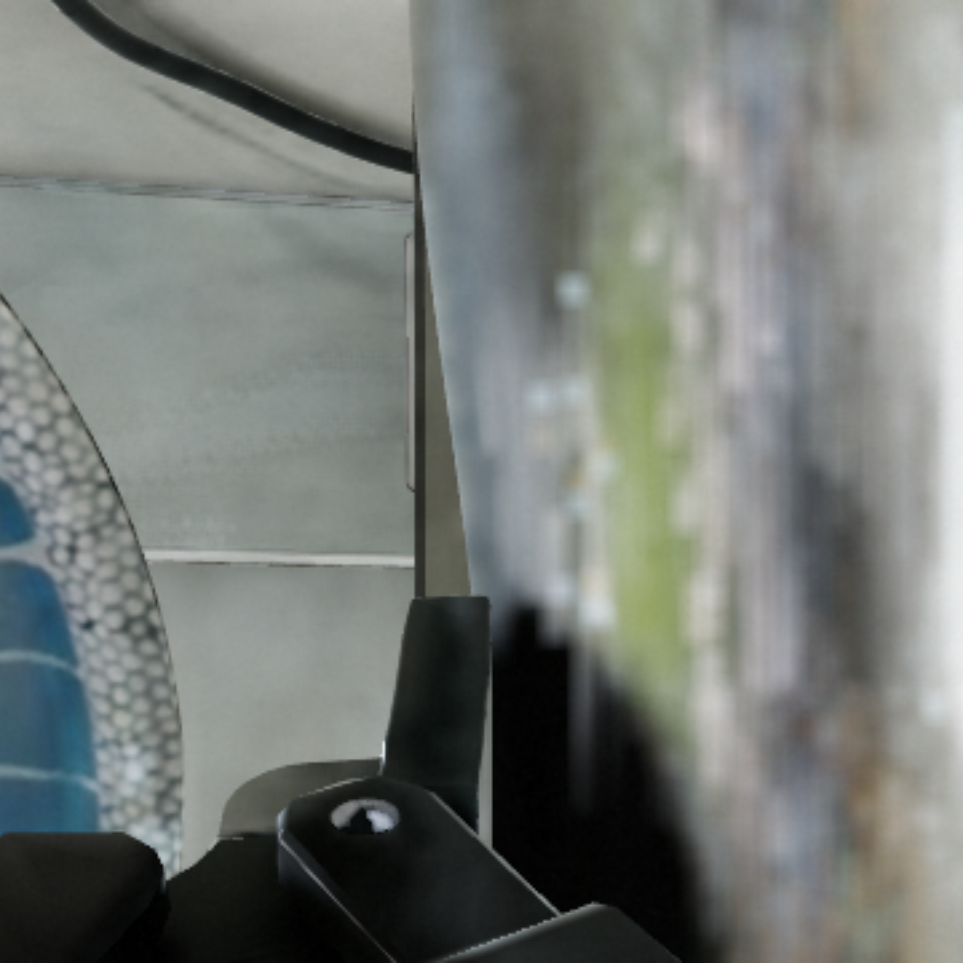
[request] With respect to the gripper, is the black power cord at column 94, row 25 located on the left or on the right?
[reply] left
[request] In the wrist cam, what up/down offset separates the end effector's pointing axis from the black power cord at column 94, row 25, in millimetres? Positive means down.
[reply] -38
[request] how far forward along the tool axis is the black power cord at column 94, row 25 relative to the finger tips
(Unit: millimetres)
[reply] 247
